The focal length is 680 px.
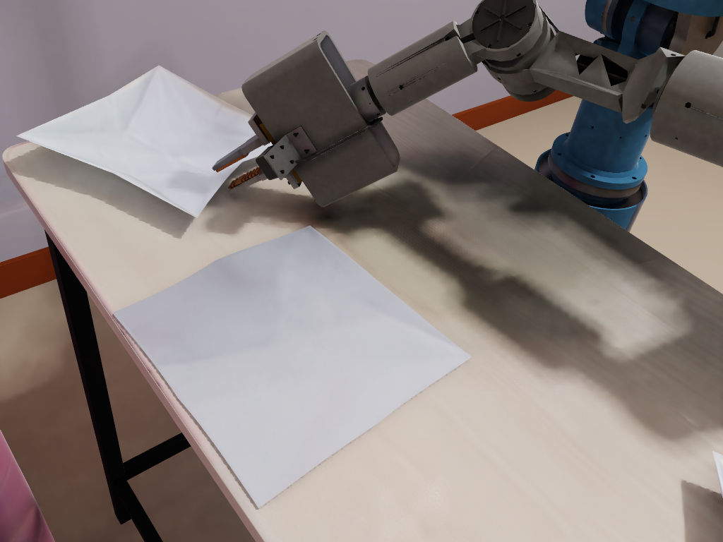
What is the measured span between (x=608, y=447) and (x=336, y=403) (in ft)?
0.68

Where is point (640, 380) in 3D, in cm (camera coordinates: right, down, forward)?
(23.3, 9.1, 57.1)

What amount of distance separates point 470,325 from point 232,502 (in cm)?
25.1

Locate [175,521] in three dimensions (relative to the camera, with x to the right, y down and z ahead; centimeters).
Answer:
(-32.6, 44.0, 120.0)

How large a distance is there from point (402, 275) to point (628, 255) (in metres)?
0.24

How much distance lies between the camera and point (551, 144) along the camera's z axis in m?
2.34

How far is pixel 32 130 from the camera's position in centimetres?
67.4

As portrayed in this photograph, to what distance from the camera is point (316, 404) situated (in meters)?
0.51

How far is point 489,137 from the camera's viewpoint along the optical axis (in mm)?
2320

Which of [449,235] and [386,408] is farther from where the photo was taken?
[449,235]

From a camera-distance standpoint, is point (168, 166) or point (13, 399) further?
point (13, 399)

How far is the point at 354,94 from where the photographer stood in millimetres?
603

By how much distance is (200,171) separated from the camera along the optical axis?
71.6cm

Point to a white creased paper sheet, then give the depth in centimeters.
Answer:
[296, 323], 57.1 centimeters

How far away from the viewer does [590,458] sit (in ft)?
1.66

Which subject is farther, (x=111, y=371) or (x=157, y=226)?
(x=111, y=371)

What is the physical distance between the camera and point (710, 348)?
0.61m

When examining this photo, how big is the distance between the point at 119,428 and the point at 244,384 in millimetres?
919
